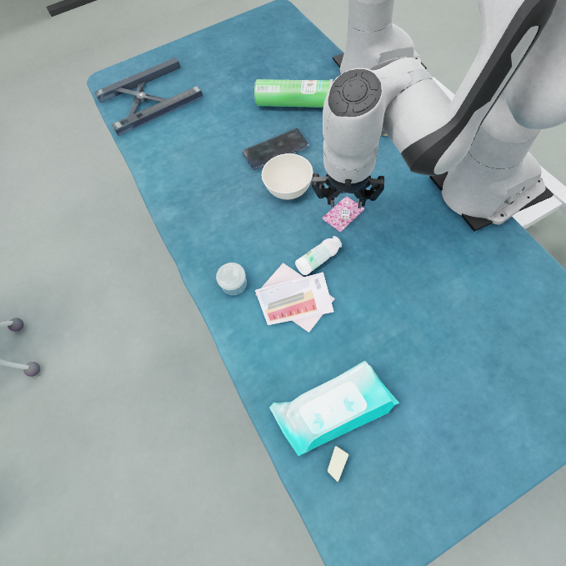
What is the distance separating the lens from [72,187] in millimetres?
2025

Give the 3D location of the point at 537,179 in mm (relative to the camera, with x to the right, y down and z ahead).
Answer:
(546, -222, 879)

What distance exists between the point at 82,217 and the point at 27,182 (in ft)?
1.335

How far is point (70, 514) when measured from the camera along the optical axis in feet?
4.541

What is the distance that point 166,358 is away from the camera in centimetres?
159.1

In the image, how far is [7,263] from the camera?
1.859 m

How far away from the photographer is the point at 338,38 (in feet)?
7.740

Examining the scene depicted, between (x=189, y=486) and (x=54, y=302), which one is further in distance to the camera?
(x=54, y=302)

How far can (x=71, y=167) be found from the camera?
2087mm

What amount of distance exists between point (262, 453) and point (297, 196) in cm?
90.1

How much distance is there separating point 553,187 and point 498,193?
0.958m

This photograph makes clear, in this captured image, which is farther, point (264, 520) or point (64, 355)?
point (64, 355)

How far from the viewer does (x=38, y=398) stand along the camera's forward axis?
61.81 inches

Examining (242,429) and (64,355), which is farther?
(64,355)

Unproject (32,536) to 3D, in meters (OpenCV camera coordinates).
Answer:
(-0.791, 0.801, 1.367)

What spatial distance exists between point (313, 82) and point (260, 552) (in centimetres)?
134.7

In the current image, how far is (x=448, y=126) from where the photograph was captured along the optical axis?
53.2 cm
